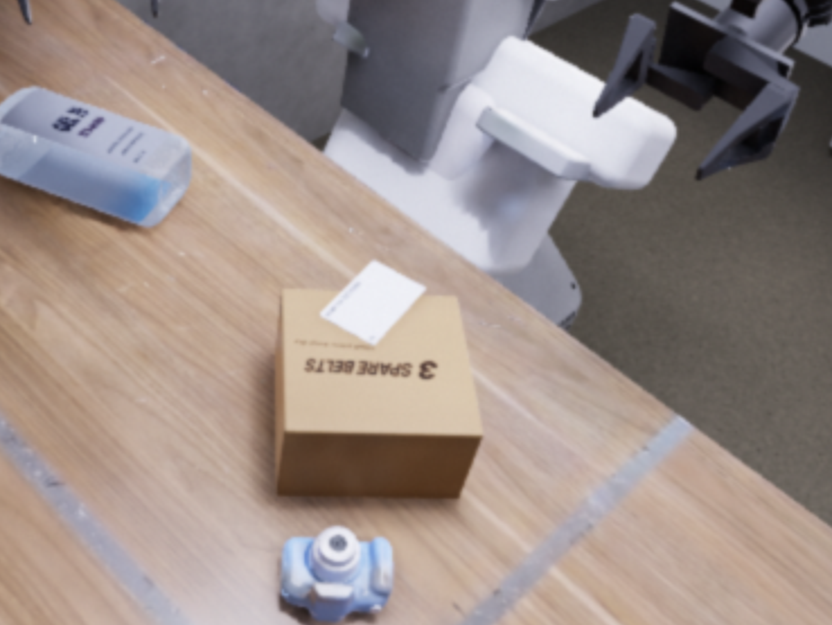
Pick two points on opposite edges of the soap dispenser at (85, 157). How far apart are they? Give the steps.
Actual size ≈ 9.7 cm
Endpoints: (70, 200), (103, 109)
Size in the image = √((103 - 70)² + (200 - 109)²) = 97 px
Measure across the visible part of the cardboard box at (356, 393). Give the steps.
Actual size ≈ 15.7 cm
Endpoints: (275, 393), (475, 393)
Size in the image = 475 - 275 = 200 px
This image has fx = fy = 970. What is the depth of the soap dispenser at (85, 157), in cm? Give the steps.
Depth = focal length × actual size / size in the image = 970 × 9.7 / 97 = 97.0 cm
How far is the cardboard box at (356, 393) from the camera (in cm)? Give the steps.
Depth = focal length × actual size / size in the image = 970 × 15.7 / 200 = 76.1 cm
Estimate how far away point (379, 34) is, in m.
1.25
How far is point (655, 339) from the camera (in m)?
2.20
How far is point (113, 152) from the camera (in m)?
0.92
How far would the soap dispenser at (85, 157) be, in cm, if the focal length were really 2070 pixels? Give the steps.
Depth = focal length × actual size / size in the image = 2070 × 9.7 / 97 = 207.0 cm
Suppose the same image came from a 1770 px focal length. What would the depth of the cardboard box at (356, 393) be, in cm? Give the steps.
Depth = focal length × actual size / size in the image = 1770 × 15.7 / 200 = 138.9 cm
